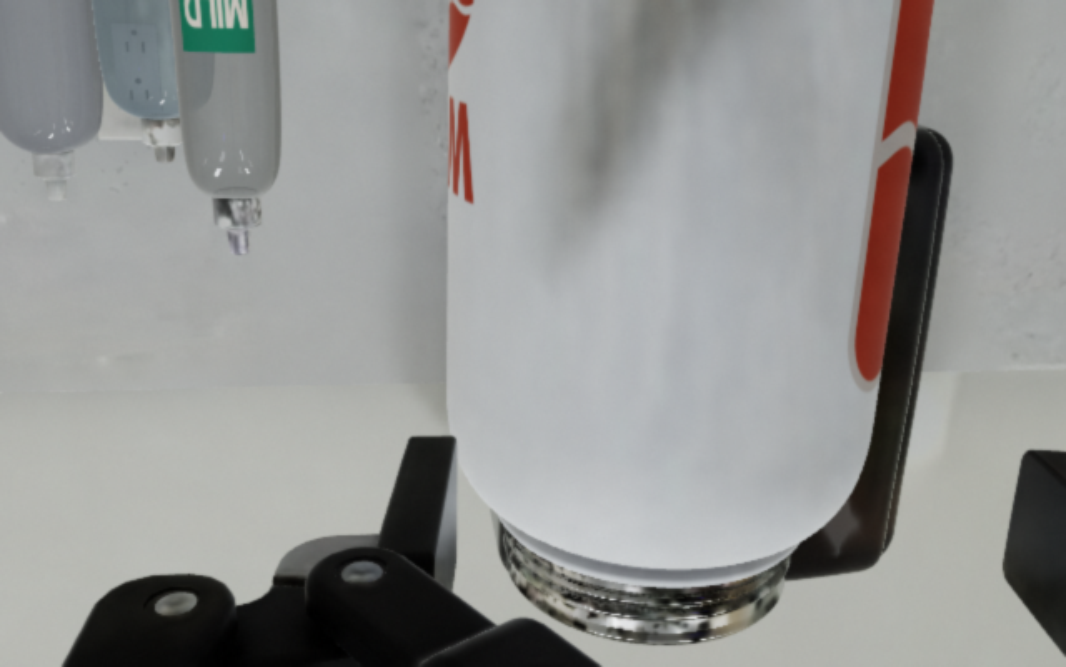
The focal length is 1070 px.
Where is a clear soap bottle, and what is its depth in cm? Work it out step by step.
Pixel: (219, 39)
Endpoints: (178, 100), (281, 96)
Span in the image = √((281 − 178)² + (100 − 96)²) = 103 px
True span ≈ 5.6 cm
Distance from the camera = focal length × true span ÷ span in the image = 1070 × 5.6 ÷ 103 = 58.2 cm
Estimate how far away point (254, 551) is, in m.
1.006
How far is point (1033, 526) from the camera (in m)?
0.154
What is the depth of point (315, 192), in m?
0.900
